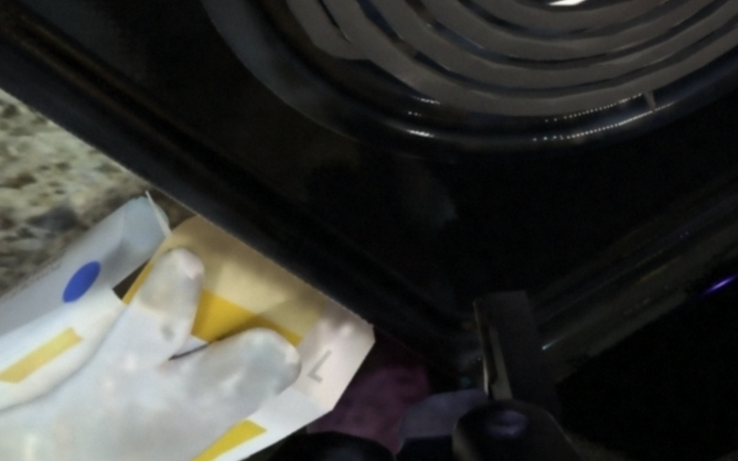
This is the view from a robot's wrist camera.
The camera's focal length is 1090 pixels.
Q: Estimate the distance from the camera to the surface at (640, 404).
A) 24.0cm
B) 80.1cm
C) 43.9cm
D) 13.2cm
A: C) 43.9cm
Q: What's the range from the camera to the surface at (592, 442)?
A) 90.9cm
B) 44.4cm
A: B) 44.4cm
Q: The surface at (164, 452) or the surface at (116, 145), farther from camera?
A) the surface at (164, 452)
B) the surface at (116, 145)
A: A) the surface at (164, 452)
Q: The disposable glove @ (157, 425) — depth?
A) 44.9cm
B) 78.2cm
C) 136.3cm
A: A) 44.9cm
